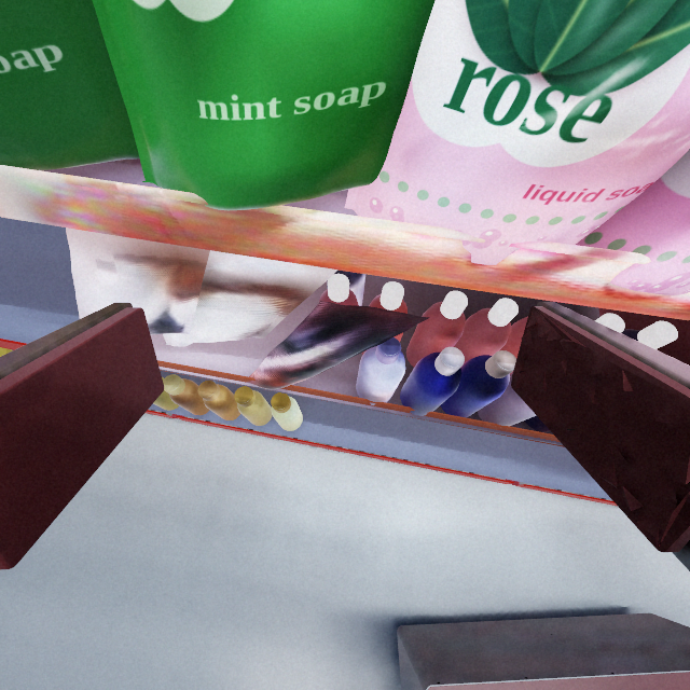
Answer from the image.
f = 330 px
From where the picture was taken, the dark pouch at x=343, y=332 is about 14.1in away.
From where the picture was taken, point x=561, y=353 is about 2.5in away.
From where the picture was taken, point x=77, y=145 is about 8.3in away.
From where the picture was taken, point x=679, y=647 is about 22.5in away.
